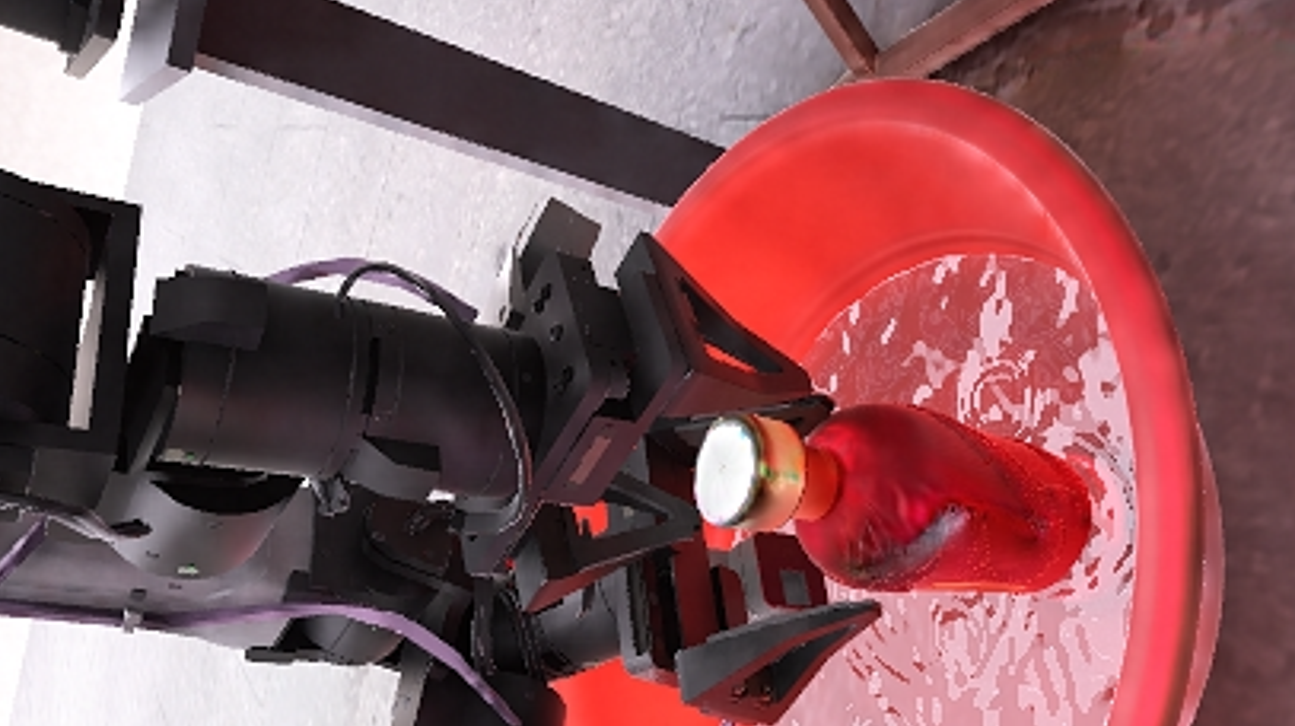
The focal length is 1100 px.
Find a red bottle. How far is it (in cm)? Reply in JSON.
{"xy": [914, 504], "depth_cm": 44.8}
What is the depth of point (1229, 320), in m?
0.534
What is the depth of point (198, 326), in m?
0.291
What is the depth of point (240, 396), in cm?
30.2
